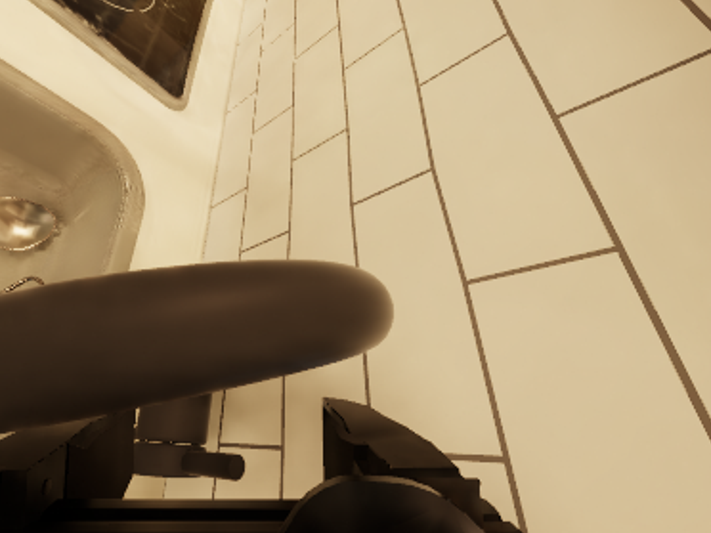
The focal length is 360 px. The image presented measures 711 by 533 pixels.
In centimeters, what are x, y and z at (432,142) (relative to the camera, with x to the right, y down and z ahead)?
(2.7, -5.2, 15.8)

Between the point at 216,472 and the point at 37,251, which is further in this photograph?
the point at 37,251

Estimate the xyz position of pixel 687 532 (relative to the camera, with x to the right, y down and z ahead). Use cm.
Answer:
(5.9, 5.1, 9.1)

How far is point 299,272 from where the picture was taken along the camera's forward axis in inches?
1.89

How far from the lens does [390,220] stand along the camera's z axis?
153 millimetres

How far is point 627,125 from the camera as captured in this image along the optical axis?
0.411 ft

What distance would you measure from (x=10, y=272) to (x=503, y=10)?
0.280 m

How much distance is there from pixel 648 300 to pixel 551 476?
48 millimetres

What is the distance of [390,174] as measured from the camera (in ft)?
0.532

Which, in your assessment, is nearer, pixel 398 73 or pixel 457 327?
pixel 457 327

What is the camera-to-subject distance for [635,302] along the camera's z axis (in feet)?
0.355

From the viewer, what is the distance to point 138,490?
0.146 metres

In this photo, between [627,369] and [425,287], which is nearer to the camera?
[627,369]

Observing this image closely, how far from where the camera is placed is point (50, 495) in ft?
0.164

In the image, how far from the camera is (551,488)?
0.332ft

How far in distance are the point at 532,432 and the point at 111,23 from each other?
29.2cm
